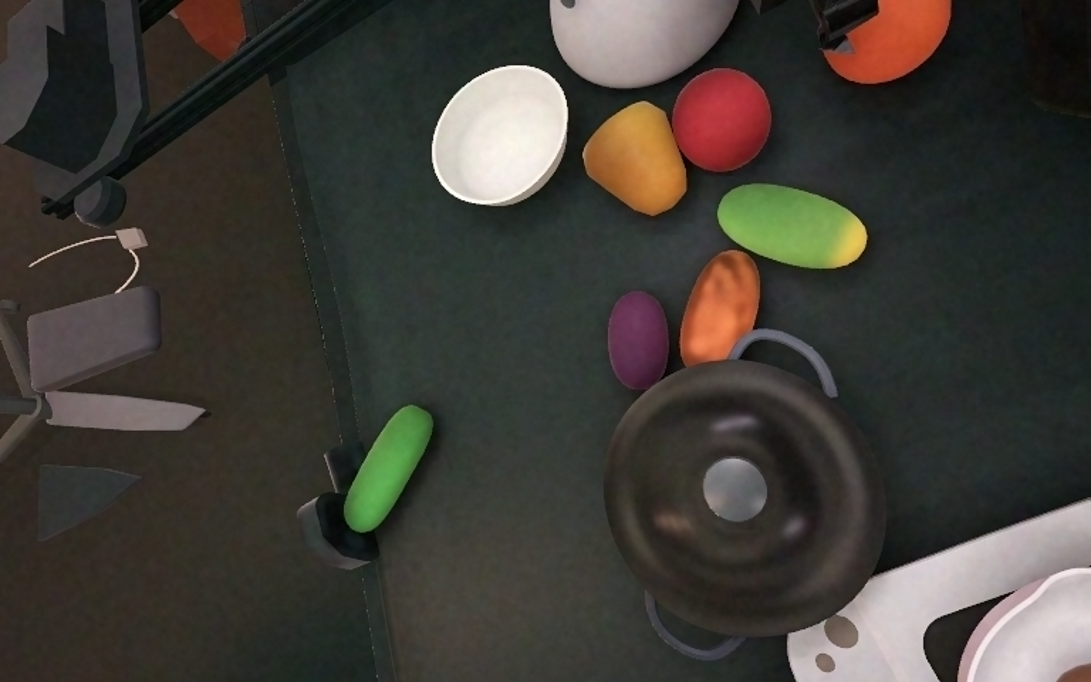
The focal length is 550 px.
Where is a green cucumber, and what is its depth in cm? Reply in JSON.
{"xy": [378, 468], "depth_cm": 34.5}
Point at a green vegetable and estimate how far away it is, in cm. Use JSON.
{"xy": [816, 218], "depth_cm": 27.4}
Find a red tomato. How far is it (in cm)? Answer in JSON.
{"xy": [715, 127], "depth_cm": 29.3}
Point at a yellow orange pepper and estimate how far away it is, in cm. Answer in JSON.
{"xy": [652, 183], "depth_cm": 30.9}
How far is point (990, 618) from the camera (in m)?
0.201
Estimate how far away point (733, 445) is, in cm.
23.2
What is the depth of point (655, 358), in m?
0.296
